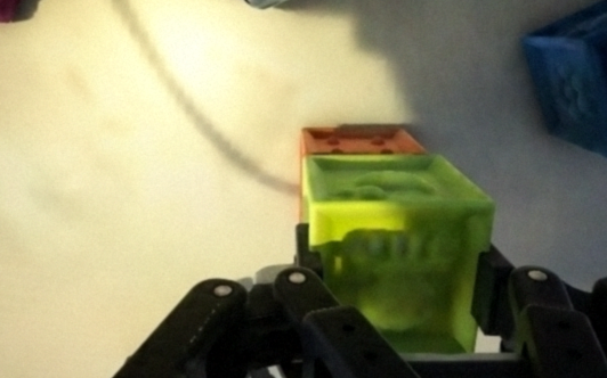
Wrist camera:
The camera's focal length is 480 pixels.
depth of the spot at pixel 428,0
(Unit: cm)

about 23.7 centimeters

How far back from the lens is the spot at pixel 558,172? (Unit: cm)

about 26.6 centimeters

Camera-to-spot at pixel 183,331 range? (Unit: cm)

about 10.1 centimeters

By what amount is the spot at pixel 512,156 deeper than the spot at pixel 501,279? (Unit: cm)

about 12.9 centimeters

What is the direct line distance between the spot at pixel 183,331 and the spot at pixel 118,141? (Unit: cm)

about 17.8 centimeters

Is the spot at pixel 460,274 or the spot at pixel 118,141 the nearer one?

the spot at pixel 460,274

